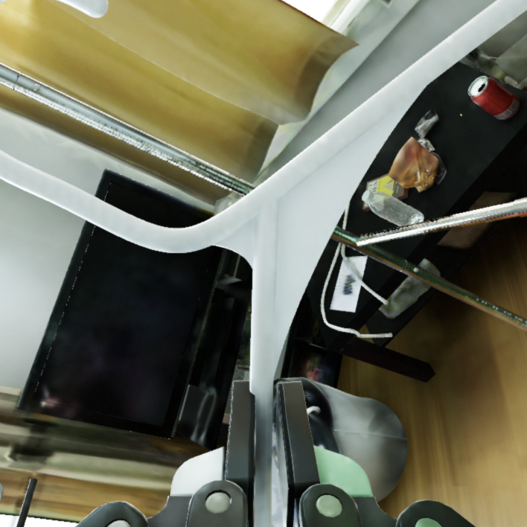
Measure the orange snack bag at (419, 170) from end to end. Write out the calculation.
Physical size ≈ 12.7 cm
Edges: (397, 154), (434, 180)
Size in the image = √((434 − 397)² + (180 − 154)²) = 45 px
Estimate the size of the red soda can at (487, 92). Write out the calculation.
Physical size ≈ 13.1 cm
Edges: (472, 82), (515, 113)
Size in the image = √((515 − 472)² + (113 − 82)²) = 53 px
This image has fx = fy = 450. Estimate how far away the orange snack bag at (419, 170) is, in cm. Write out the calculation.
Distance from the camera = focal length × physical size ÷ size in the image = 450 × 12.7 ÷ 45 = 127.0 cm
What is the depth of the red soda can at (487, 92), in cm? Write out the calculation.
Distance from the camera = focal length × physical size ÷ size in the image = 450 × 13.1 ÷ 53 = 111.2 cm
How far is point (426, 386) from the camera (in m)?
1.603
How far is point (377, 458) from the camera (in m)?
1.487
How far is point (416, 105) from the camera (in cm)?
151.5
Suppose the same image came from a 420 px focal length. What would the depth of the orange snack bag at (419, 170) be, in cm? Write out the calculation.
Distance from the camera = focal length × physical size ÷ size in the image = 420 × 12.7 ÷ 45 = 118.5 cm
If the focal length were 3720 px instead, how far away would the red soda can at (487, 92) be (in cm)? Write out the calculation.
Distance from the camera = focal length × physical size ÷ size in the image = 3720 × 13.1 ÷ 53 = 919.5 cm
